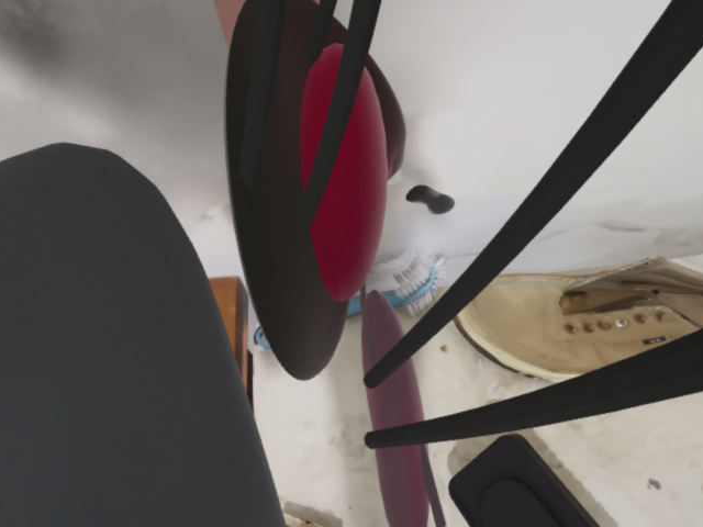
- camera proximity the blue long handled brush located at (x=428, y=282) vs the spot at (x=131, y=440): spot at (x=131, y=440)
- nearer the camera, the spot at (x=650, y=270) or the spot at (x=179, y=381): spot at (x=179, y=381)
- farthest of the spot at (x=331, y=113) and the spot at (x=406, y=494): spot at (x=406, y=494)
- viewer distance to the spot at (x=9, y=192) (millimetres): 135
- depth reading for the spot at (x=3, y=262) (millimetres): 116
